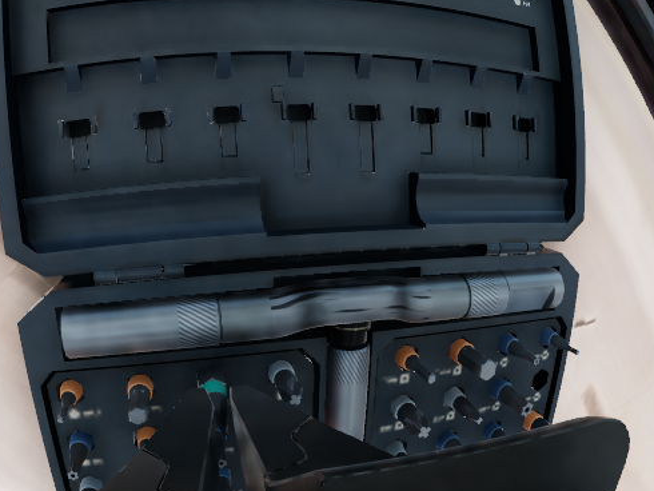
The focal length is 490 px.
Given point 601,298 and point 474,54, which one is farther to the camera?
point 601,298

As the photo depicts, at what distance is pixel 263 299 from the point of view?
0.111 m

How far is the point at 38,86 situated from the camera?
9.7cm

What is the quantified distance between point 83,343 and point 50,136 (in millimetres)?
50

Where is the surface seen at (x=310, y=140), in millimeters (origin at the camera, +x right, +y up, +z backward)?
(-3, 26, -120)

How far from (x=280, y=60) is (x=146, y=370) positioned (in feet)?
0.273

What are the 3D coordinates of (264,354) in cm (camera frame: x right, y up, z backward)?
(-1.5, -2.7, -11.7)

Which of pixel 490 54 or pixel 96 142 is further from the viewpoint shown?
pixel 490 54

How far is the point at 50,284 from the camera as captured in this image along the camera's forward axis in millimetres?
113

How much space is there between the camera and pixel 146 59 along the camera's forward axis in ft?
0.333

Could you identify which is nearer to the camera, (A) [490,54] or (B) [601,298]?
(A) [490,54]

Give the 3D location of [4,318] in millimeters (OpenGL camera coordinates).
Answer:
(-86, -18, -109)

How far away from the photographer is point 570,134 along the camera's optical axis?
139mm

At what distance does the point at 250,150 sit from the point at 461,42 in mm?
69

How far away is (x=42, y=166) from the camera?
10.0 cm

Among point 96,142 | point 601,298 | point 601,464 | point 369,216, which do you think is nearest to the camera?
point 601,464

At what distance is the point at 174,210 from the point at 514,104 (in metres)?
0.104

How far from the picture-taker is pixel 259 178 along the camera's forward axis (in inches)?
4.41

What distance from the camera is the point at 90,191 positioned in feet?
0.327

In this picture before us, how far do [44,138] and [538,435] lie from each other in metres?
0.112

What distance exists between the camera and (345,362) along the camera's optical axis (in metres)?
0.119

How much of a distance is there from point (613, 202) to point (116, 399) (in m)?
0.187

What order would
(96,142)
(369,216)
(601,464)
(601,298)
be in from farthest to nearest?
(601,298), (369,216), (96,142), (601,464)
